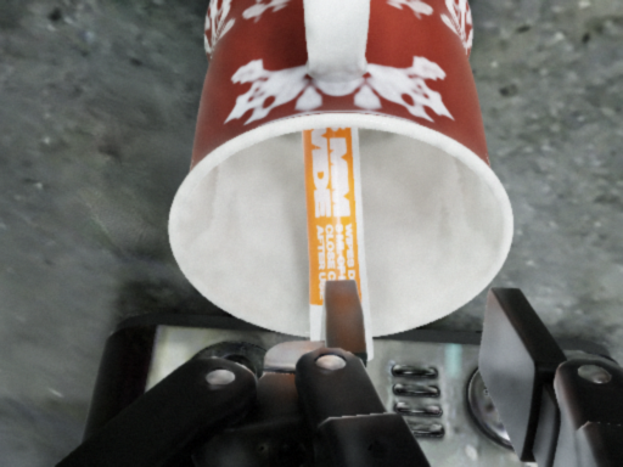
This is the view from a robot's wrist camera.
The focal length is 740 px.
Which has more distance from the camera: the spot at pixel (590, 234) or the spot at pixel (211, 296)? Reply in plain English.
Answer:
The spot at pixel (590, 234) is the more distant one.
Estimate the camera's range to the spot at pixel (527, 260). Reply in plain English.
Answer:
It's roughly 0.352 meters from the lens.
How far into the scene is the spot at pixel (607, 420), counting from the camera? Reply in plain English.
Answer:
About 0.112 meters from the camera.
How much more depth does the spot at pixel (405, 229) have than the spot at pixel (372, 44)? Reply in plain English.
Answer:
Around 0.059 meters deeper.
